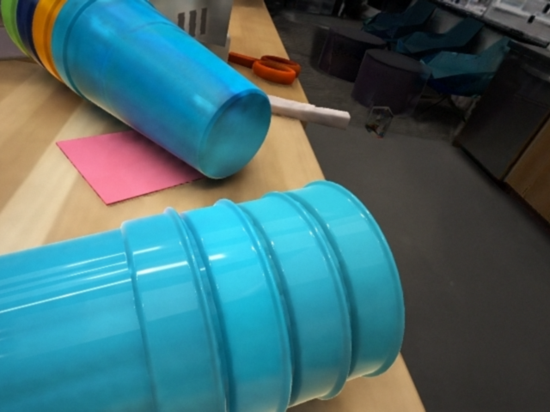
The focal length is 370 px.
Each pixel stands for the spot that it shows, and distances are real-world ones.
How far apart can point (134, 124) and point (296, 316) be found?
7.77 inches

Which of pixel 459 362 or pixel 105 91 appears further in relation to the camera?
pixel 459 362

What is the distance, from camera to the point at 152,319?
0.086 metres

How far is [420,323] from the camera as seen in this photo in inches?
59.91

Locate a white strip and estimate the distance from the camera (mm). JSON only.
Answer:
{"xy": [292, 112], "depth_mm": 377}

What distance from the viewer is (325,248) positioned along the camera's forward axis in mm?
109

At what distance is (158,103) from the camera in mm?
220

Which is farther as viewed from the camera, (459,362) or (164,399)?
(459,362)

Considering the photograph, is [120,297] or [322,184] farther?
[322,184]

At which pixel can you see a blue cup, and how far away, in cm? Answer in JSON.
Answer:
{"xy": [211, 109], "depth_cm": 20.7}

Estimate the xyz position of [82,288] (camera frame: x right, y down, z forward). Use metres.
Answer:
(-0.047, 0.020, 0.088)

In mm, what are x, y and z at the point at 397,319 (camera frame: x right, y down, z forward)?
(37, 34, 114)

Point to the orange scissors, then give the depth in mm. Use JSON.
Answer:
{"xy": [290, 69], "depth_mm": 466}

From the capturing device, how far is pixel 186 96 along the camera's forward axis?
21.2 centimetres

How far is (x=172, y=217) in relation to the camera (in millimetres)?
110

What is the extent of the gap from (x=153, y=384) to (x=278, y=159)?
0.237m

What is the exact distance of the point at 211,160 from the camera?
0.226m

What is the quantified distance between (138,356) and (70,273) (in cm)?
2.7

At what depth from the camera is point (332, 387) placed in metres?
0.116

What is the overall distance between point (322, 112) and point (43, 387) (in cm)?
34.5
